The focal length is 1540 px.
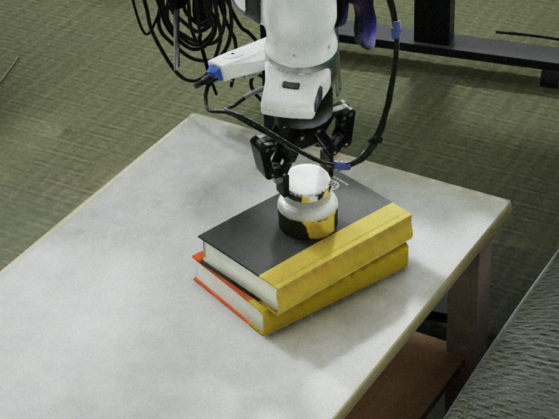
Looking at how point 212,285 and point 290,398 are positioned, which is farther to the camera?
point 212,285

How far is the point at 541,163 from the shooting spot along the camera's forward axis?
312.8cm

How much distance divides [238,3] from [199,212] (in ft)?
1.50

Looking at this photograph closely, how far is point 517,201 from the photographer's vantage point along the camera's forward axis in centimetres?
301.5

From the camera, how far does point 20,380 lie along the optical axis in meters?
1.93

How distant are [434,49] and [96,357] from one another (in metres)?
1.66

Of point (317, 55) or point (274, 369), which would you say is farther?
point (274, 369)

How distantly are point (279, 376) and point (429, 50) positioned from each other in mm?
1641

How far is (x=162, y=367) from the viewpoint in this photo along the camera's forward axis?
1.94 metres

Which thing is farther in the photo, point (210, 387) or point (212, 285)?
point (212, 285)

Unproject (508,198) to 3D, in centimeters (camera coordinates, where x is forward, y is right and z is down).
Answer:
(302.7, 45.1, -2.2)

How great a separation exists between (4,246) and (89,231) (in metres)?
0.80

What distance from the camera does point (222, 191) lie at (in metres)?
2.27

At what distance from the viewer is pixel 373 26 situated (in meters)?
2.36

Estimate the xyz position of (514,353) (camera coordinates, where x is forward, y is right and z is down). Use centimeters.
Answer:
(200.6, 30.7, 18.9)

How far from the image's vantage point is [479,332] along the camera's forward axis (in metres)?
2.32

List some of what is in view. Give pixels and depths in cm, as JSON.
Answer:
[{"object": "black book", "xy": [269, 273], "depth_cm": 195.2}, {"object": "candle container", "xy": [311, 215], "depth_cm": 198.5}]

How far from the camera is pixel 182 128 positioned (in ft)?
7.96
